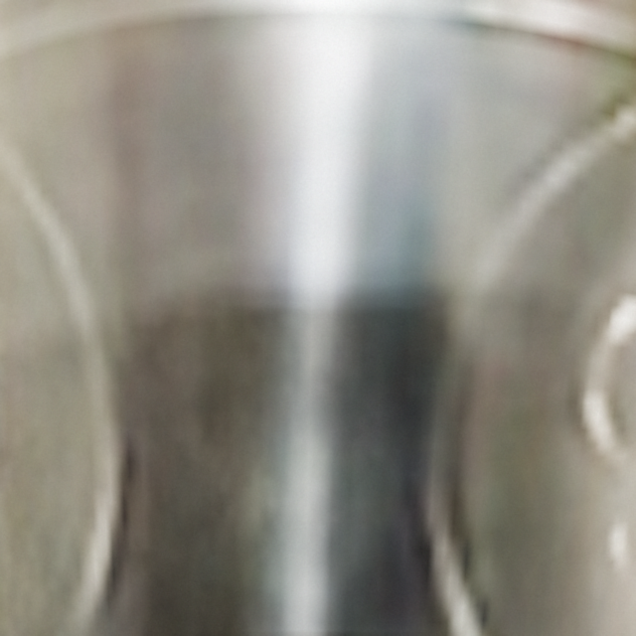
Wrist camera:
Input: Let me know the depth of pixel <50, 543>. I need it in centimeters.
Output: About 4.3 centimeters
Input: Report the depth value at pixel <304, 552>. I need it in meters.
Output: About 0.037 meters
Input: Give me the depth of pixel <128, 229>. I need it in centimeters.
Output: About 3.8 centimeters
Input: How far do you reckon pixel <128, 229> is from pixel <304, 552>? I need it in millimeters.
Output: About 23 millimeters
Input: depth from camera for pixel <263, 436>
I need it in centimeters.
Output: About 3.7 centimeters
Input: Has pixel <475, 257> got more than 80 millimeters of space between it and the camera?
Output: No
